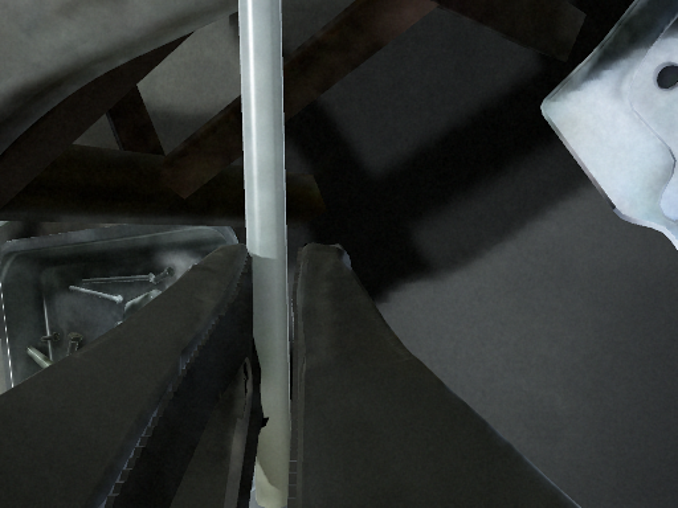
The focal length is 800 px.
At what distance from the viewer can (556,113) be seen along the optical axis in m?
0.288

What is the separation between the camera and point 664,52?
0.265 metres

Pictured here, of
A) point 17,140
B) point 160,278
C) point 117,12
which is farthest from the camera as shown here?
point 160,278

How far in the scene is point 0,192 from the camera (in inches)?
9.82

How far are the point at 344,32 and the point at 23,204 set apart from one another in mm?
140

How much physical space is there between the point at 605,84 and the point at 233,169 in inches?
7.99

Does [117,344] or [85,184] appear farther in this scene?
[85,184]

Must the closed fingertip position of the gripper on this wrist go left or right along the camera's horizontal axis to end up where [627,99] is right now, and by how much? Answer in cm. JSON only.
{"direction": "right", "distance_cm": 10.5}

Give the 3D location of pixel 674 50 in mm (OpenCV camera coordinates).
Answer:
(110, -67, 263)

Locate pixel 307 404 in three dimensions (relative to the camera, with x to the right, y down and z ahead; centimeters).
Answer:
(-0.2, 1.0, 5.1)

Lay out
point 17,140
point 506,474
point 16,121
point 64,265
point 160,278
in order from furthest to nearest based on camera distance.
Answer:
point 64,265
point 160,278
point 17,140
point 16,121
point 506,474

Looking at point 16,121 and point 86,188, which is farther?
point 86,188

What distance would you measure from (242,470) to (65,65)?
4.91 inches

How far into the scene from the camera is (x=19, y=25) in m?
0.172

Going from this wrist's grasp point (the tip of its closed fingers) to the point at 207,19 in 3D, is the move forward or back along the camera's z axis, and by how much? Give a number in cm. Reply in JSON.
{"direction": "forward", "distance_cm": 8.2}

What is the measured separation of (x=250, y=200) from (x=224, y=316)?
21mm

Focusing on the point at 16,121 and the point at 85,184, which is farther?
the point at 85,184

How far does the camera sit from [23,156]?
23.5 centimetres

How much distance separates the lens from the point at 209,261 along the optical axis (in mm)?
86

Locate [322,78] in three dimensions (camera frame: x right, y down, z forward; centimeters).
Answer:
(-0.7, -7.1, 32.5)

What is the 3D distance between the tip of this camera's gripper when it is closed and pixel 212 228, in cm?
40.5

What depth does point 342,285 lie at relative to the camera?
0.078 meters

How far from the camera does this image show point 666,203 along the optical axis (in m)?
0.268

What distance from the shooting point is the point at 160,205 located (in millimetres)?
365

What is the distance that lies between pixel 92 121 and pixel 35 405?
0.196 meters

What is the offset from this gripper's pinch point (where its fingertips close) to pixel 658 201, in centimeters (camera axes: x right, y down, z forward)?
(11.4, -2.2, 17.4)

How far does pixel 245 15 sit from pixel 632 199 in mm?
222
